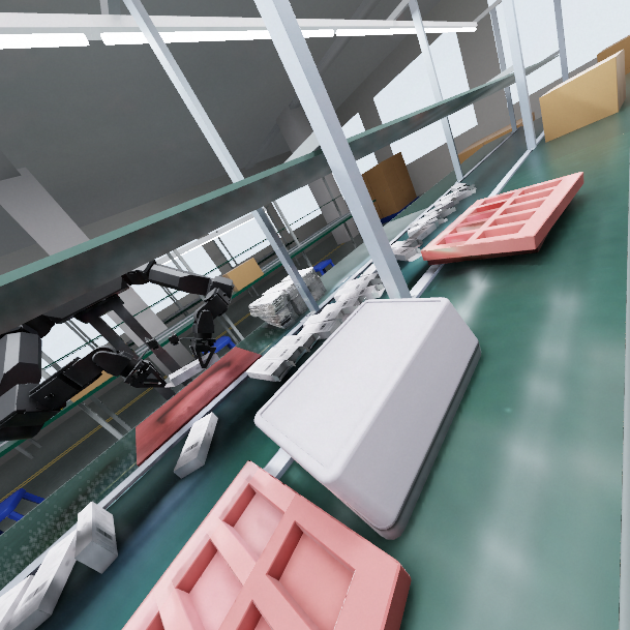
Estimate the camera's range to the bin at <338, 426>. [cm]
31.4
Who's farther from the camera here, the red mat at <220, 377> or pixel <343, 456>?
red mat at <220, 377>
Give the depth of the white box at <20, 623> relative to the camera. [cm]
43.1
